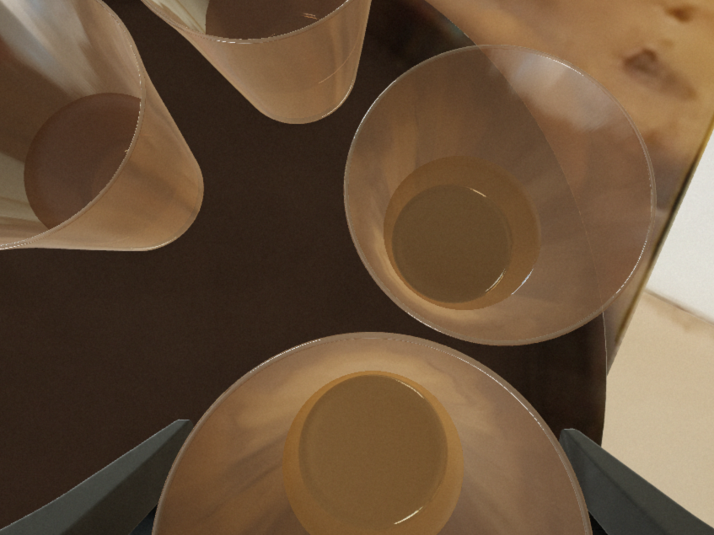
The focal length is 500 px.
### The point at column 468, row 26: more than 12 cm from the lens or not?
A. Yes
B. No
A

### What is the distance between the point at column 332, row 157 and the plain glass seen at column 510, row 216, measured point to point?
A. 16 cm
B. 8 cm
B

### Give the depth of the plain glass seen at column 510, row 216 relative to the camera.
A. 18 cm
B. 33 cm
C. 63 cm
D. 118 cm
A

